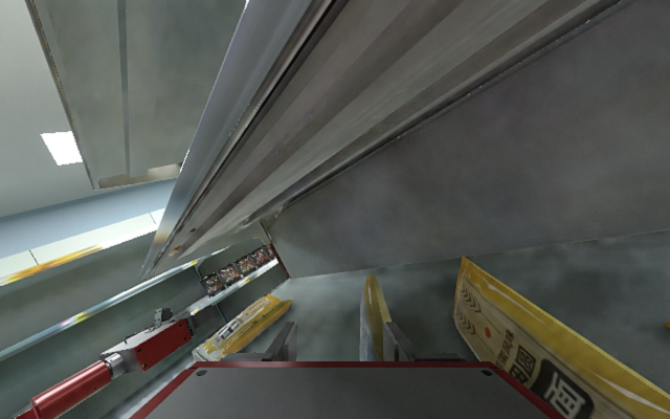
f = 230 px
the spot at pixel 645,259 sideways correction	0.358 m right
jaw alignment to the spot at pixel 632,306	0.289 m right and 0.016 m up
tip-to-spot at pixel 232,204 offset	0.147 m left, 0.129 m up and 0.119 m forward
